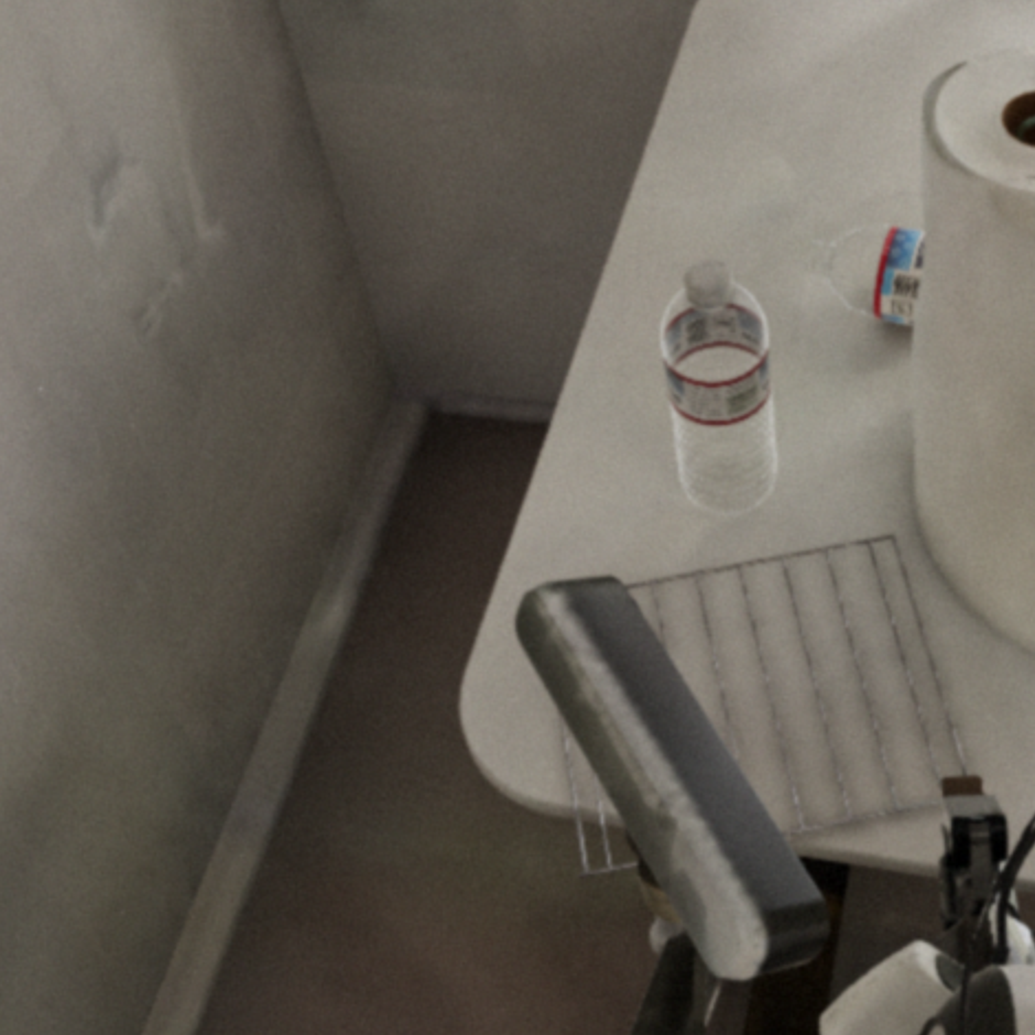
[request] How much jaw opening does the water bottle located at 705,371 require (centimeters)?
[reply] Around 6.2cm
